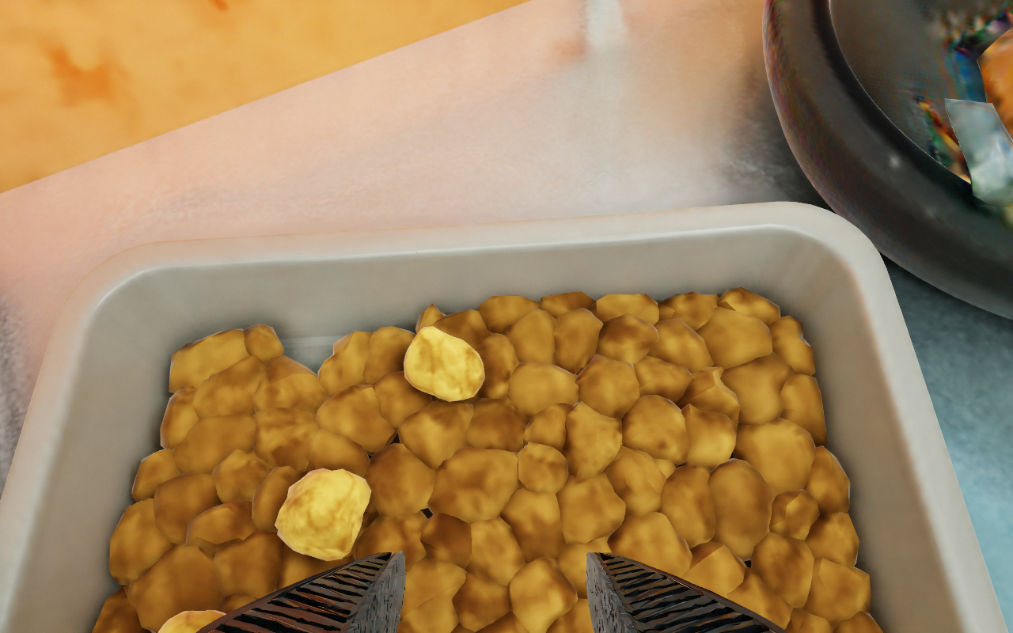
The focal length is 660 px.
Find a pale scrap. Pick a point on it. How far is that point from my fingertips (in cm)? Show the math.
Where the fingertips would meet: at (496, 565), depth ≈ 15.7 cm
Pale scrap: at (975, 133), depth ≈ 23.7 cm
Forward = object depth - fingertip depth = 23.7 - 15.7 = 8.0 cm
Right of the fingertips ≈ 17.0 cm
Down from the fingertips ≈ -12.4 cm
Straight-line distance = sqrt(forward^2 + right^2 + down^2) = sqrt(8.0^2 + 17.0^2 + (-12.4)^2) = 22.5 cm
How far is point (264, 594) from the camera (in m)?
0.23
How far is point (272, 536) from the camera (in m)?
0.24
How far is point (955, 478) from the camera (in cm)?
21.2
